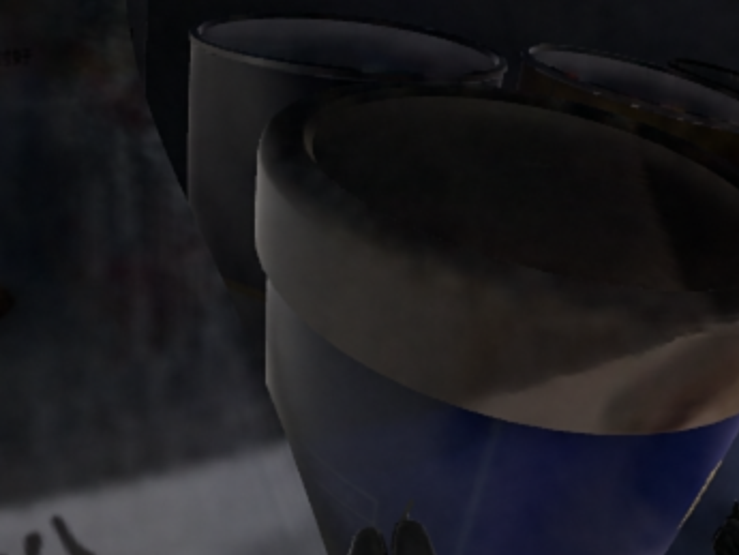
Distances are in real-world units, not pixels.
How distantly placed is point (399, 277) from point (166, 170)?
0.273 feet

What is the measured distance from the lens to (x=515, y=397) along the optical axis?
3.51 inches

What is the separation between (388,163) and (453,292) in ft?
0.16

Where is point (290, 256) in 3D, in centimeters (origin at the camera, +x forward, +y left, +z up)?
(10.7, 1.3, 0.4)

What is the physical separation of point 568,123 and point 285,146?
0.09 m

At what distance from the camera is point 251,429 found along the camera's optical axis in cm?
12.8

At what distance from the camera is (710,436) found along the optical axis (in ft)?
0.34

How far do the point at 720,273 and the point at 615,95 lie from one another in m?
0.14

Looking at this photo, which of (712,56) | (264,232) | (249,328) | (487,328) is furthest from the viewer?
(712,56)

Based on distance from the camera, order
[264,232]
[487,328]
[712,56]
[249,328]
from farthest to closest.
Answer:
[712,56] > [249,328] > [264,232] > [487,328]

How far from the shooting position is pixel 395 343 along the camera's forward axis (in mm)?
94

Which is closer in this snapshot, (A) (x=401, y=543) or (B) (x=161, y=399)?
(A) (x=401, y=543)

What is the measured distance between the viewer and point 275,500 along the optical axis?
12.5 cm

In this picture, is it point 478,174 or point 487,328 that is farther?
point 478,174

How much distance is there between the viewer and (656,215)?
12.0 cm

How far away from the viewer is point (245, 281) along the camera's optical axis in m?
0.23

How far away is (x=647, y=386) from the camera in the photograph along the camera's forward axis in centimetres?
8.5

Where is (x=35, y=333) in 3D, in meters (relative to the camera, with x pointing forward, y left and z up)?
(0.113, 0.065, -0.011)

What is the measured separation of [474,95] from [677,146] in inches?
2.43

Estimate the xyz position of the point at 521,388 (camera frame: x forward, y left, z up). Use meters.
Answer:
(0.088, -0.021, -0.016)

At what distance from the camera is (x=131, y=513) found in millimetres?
107

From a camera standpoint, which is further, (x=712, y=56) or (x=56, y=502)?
(x=712, y=56)

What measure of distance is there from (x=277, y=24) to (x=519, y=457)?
0.742ft
